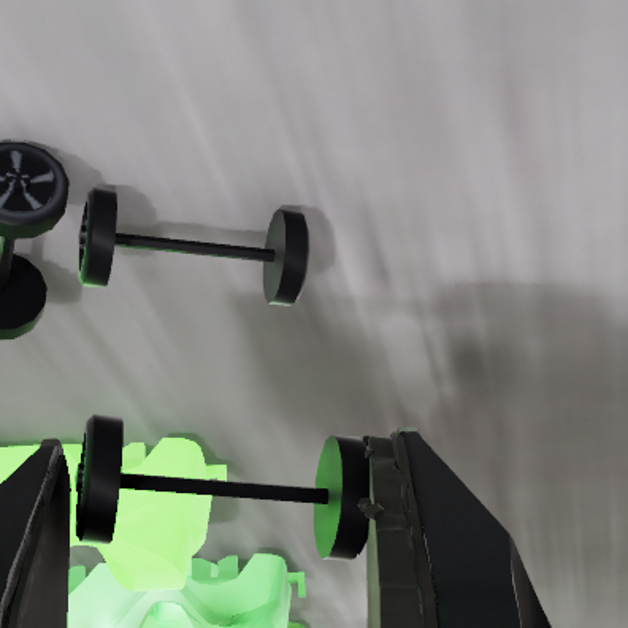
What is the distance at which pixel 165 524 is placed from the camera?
0.738 ft

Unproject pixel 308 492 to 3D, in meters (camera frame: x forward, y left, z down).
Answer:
(0.134, 0.001, 0.018)

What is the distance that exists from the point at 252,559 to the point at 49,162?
0.136 m

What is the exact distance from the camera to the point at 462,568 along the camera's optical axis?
112 millimetres

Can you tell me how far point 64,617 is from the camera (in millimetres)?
130

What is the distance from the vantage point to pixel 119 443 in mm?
126

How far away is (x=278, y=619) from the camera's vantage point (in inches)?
11.04

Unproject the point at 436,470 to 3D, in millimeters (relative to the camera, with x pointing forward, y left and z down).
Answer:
(128, -12, 15)

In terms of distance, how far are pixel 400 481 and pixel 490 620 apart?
22mm

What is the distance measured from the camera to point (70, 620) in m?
0.270

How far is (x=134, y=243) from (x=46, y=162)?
0.016 m

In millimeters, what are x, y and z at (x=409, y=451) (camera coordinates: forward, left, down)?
(132, -9, 13)

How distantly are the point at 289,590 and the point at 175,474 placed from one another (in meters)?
0.076

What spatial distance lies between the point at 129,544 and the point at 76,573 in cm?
6.3

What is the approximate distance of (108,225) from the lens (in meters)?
0.162

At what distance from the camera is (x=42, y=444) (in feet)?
0.443

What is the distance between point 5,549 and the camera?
11.5cm
